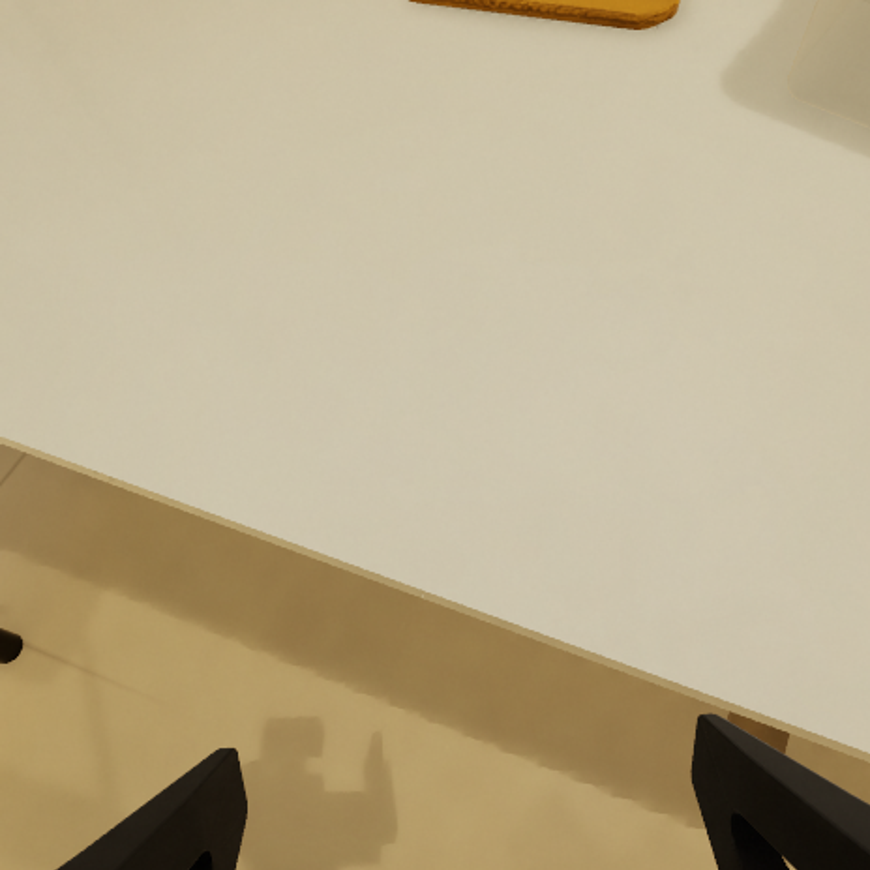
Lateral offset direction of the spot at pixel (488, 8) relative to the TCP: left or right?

right

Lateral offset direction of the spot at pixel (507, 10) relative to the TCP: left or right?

right

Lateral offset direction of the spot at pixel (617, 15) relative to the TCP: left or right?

right

